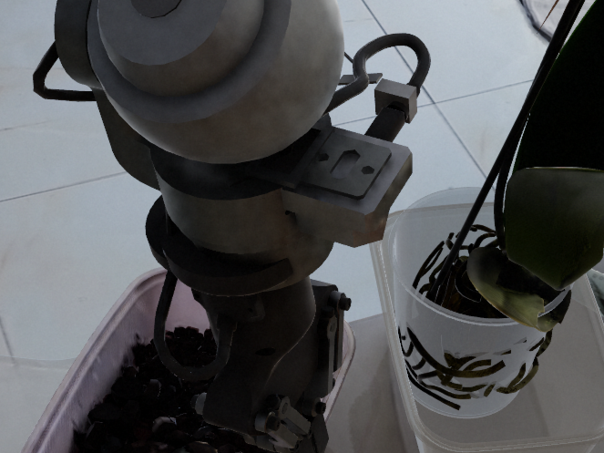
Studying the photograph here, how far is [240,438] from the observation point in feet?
2.853

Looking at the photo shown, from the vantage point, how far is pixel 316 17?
532 mm

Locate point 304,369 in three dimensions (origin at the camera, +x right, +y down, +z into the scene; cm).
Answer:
(0.1, 6.8, 69.0)

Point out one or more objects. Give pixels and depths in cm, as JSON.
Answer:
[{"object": "potted orchid", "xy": [592, 162], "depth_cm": 85.4}]

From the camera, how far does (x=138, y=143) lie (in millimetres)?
603

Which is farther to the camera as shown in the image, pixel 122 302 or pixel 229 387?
pixel 122 302

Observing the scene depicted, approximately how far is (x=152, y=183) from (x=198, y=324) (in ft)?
1.070

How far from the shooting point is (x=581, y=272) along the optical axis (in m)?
0.787

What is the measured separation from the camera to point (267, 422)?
64.9cm

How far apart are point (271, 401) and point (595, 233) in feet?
0.717

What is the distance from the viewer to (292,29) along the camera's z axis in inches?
20.52

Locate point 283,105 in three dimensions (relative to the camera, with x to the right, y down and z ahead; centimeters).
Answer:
(-0.7, -4.4, 53.2)

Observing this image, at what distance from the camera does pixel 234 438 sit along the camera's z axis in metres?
0.869

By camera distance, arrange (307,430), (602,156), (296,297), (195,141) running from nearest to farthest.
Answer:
(195,141) → (296,297) → (307,430) → (602,156)

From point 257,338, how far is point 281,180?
100 mm

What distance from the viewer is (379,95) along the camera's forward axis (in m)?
0.612

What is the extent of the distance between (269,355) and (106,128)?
0.126 metres

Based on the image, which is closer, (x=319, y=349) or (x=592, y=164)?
(x=319, y=349)
